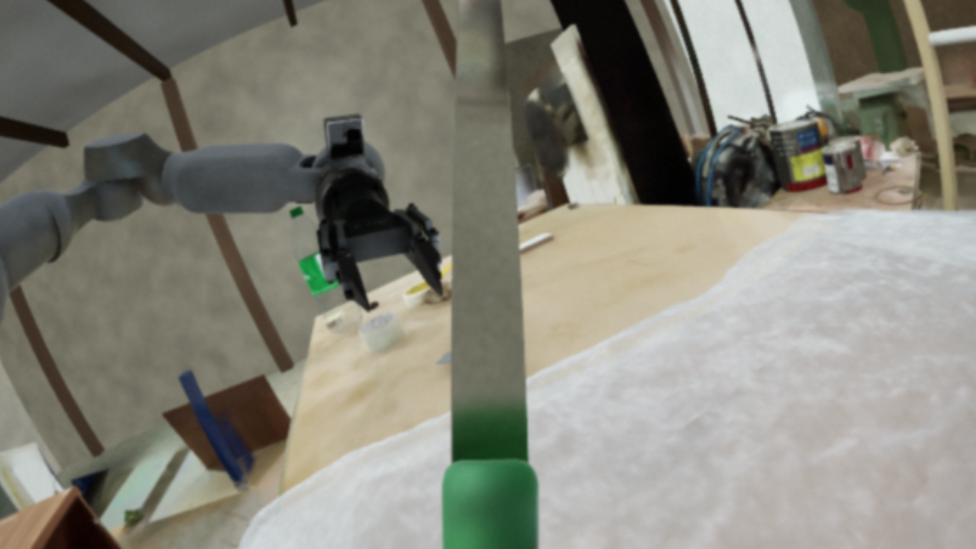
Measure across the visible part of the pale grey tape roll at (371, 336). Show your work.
Actual size: about 7.9 cm
Edge pixels: (363, 342), (400, 324)
Apparent size = sqrt((400 - 363)^2 + (342 - 324)^2) = 41 px
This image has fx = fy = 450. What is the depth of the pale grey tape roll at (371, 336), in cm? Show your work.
Depth = focal length * actual size / apparent size = 450 * 7.9 / 41 = 86.7 cm
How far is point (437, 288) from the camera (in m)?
0.30
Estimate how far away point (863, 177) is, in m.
0.90
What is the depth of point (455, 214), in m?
0.14
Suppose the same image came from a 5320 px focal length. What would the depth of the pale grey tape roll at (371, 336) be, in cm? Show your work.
Depth = focal length * actual size / apparent size = 5320 * 7.9 / 41 = 1025.1 cm
